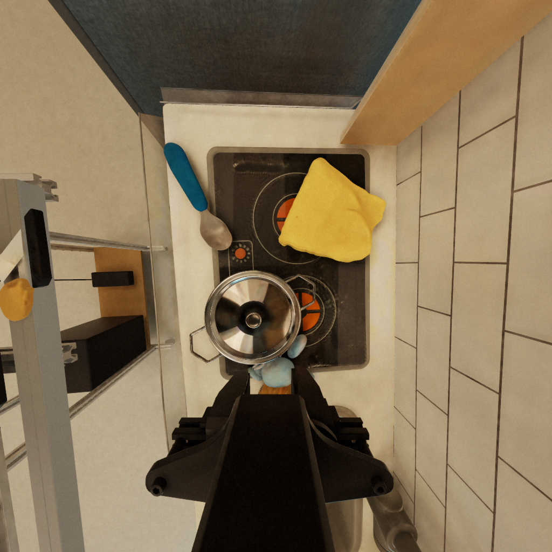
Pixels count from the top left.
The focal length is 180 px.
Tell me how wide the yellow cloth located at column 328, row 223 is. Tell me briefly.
Close to 9.4 centimeters.
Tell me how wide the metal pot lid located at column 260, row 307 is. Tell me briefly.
Close to 8.3 centimeters.
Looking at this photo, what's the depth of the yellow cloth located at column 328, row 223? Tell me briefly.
Close to 20.9 centimeters.
